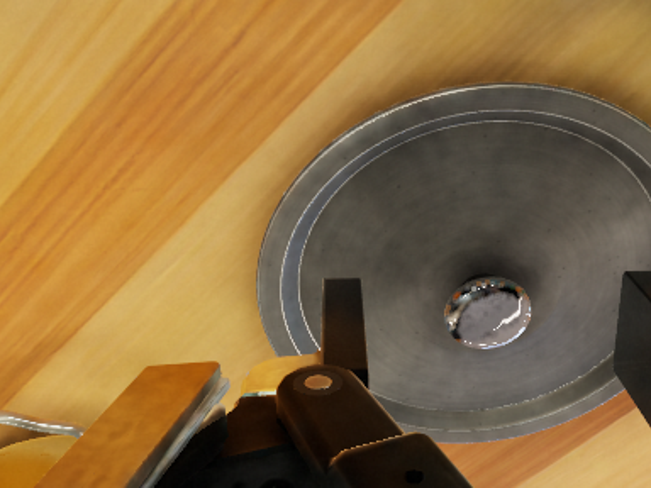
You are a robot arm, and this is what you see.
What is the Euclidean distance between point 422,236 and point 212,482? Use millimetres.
distance from point 422,236 to point 212,482 is roughly 86mm
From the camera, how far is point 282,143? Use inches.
In camera coordinates, point 282,143 has a depth of 7in.
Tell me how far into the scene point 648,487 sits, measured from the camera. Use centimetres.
Point 648,487 has a depth from the camera of 24cm.
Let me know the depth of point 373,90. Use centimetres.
Point 373,90 has a depth from the camera of 17cm.
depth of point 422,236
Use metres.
The z-distance from the camera to point 422,236 is 0.18m.
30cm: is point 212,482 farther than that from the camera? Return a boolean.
false
